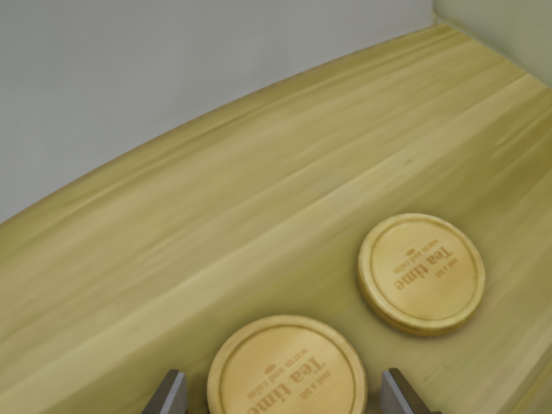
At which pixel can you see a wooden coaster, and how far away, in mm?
[299, 376], 184 mm

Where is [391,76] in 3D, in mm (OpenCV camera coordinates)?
(102, -116, 348)

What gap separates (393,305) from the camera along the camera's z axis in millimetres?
206

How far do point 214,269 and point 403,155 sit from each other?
0.506ft

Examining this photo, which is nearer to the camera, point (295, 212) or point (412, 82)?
point (295, 212)

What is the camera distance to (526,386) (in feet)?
0.600

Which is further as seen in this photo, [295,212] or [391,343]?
[295,212]

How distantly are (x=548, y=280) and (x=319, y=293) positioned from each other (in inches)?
5.87

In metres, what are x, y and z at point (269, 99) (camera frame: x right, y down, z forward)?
(-0.005, -0.085, 0.324)

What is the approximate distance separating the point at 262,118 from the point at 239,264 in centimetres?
12.6

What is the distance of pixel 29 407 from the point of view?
0.578 ft

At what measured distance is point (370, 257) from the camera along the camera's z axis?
0.224 metres

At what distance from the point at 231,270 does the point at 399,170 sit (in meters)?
0.133

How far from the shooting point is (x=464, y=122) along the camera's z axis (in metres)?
0.312

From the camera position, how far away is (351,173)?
0.275 meters

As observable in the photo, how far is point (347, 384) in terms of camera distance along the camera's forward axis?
0.596 feet

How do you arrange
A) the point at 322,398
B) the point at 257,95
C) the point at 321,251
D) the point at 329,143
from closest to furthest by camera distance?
the point at 322,398
the point at 321,251
the point at 329,143
the point at 257,95

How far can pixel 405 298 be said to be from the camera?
209 millimetres
